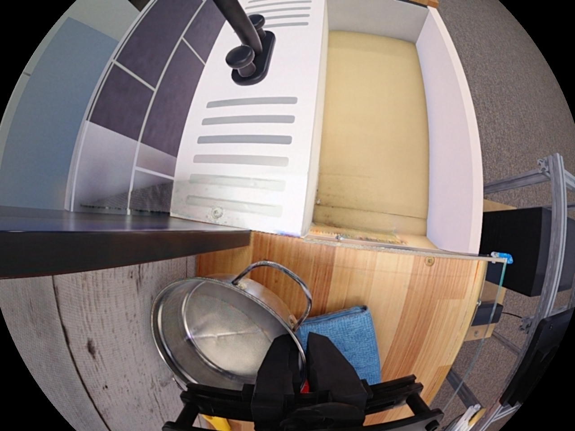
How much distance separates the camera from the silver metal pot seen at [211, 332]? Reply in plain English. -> 12.1 cm from the camera.
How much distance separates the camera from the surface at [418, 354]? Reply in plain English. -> 12.3 cm from the camera.
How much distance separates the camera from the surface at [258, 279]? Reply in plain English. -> 14.9 cm from the camera.
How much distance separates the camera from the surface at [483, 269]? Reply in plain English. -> 11.5 cm from the camera.
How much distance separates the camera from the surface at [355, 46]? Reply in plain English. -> 23.1 cm from the camera.
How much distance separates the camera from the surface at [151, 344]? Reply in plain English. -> 10.3 cm from the camera.
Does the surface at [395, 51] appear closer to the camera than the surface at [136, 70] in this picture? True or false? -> false
